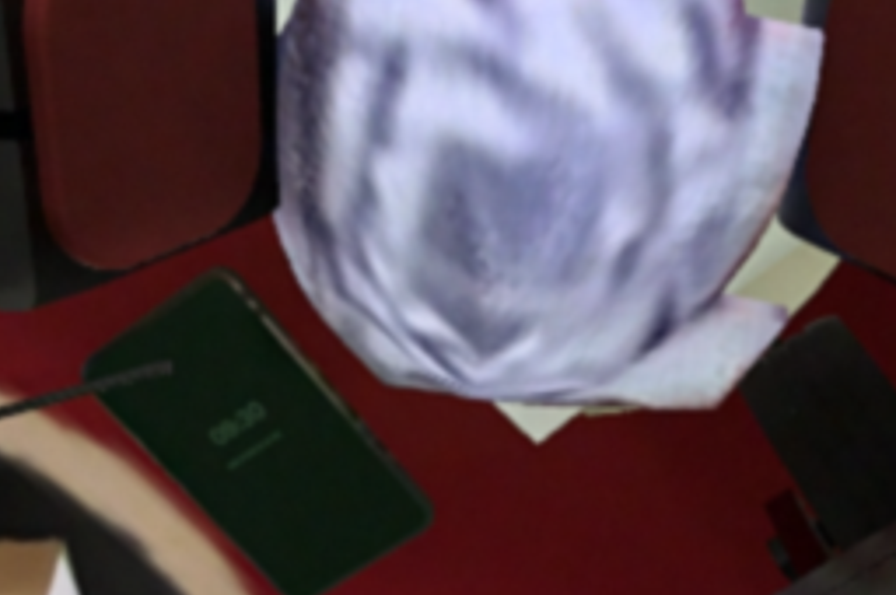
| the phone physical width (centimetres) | 8 |
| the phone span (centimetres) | 15 |
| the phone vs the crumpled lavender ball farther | phone |
